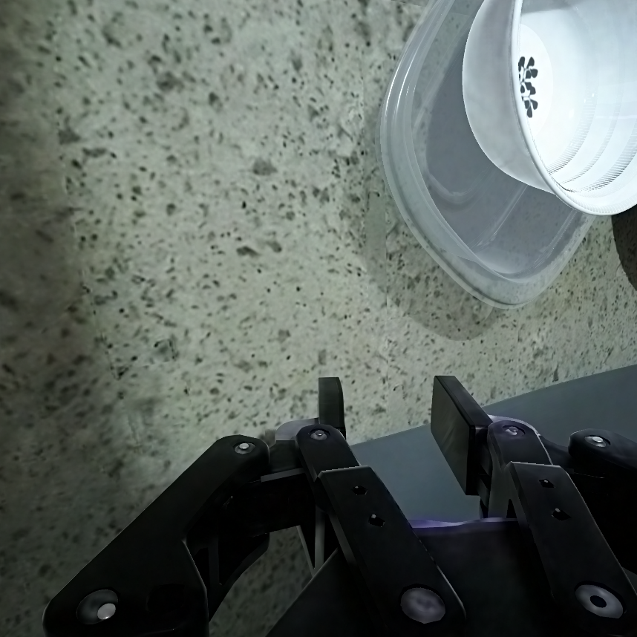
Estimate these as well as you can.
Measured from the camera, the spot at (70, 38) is 18cm away.
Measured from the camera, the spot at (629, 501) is 12cm away.
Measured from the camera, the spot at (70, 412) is 20cm away.
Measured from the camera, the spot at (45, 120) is 18cm away.
